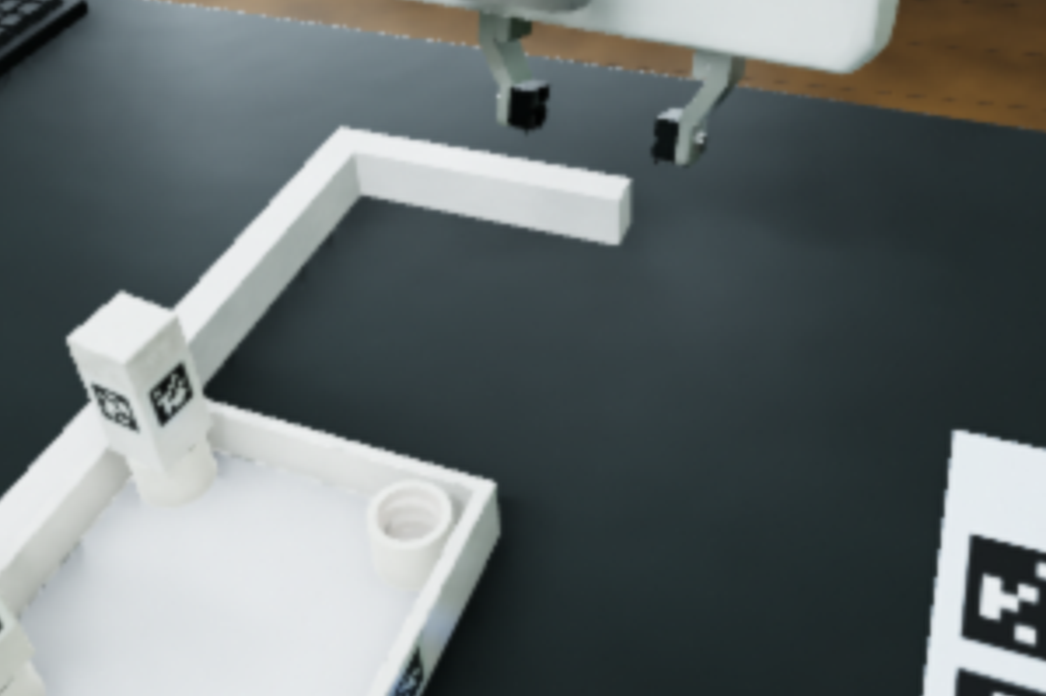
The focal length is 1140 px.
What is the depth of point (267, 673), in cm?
40.9
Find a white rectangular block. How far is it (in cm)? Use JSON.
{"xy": [138, 375], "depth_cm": 42.3}
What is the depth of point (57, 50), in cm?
81.5
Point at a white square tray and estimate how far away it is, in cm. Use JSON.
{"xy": [225, 582], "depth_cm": 44.1}
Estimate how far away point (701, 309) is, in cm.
54.9
